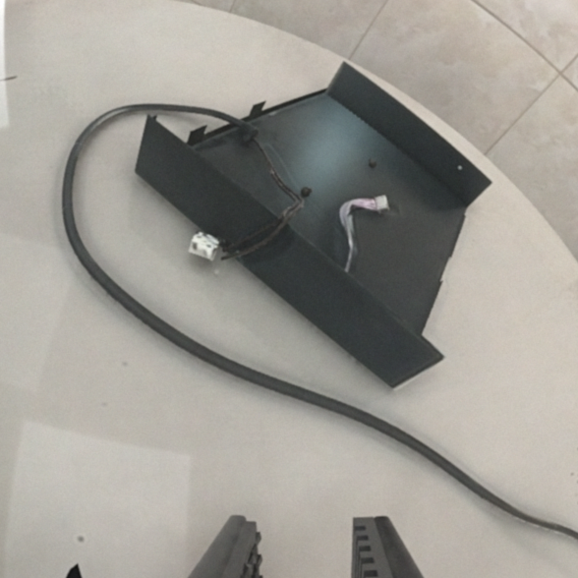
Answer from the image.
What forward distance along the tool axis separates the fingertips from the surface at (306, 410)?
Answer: Roughly 9.5 cm.
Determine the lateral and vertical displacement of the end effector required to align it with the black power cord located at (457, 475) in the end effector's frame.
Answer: Aligning the claw with the black power cord located at (457, 475) in the gripper's own frame takes 7.2 cm to the right and 2.2 cm down.
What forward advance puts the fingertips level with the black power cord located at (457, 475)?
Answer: Around 11.1 cm to go.
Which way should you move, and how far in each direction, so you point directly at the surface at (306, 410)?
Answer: Shift it 0.3 cm to the left and 1.8 cm up.
